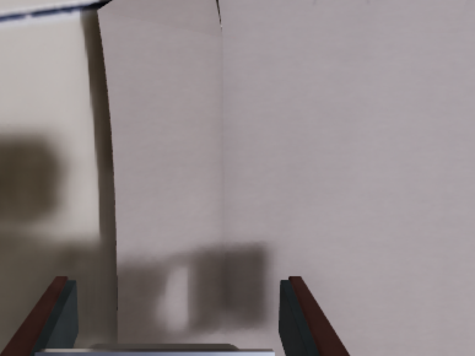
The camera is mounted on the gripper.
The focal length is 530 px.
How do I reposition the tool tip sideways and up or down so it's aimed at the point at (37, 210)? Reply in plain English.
Adjust 55 millimeters left and 24 millimeters up.

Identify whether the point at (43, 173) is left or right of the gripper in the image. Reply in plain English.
left

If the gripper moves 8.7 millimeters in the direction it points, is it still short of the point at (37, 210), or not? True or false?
true

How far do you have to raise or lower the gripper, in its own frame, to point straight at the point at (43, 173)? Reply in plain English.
You need 38 millimeters up.

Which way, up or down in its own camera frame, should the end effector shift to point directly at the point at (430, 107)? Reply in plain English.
Up.

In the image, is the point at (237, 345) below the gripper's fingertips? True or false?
True.

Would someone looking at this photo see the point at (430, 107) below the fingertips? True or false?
False.

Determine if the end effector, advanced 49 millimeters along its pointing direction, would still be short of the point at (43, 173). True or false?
false

